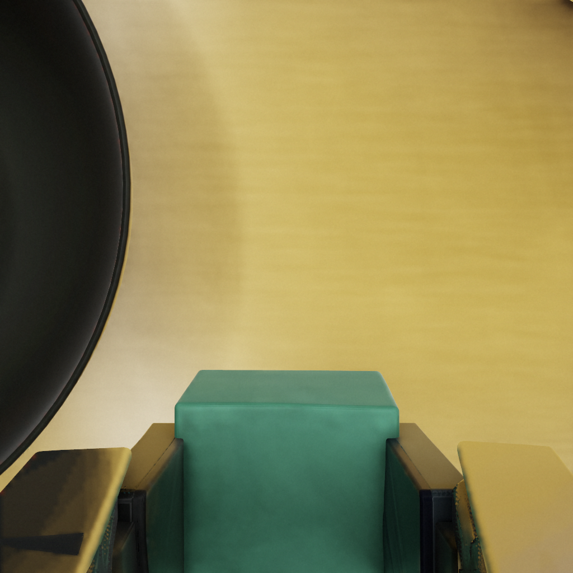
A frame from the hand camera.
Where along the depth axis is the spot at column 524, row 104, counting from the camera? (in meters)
About 0.216 m.
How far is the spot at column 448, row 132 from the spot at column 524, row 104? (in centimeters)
About 2.6 cm.
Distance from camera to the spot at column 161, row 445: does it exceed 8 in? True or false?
False.
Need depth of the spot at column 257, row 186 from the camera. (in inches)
About 8.4 in.
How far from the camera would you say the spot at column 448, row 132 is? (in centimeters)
About 21.6 cm.
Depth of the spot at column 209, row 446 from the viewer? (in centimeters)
About 10.1 cm.
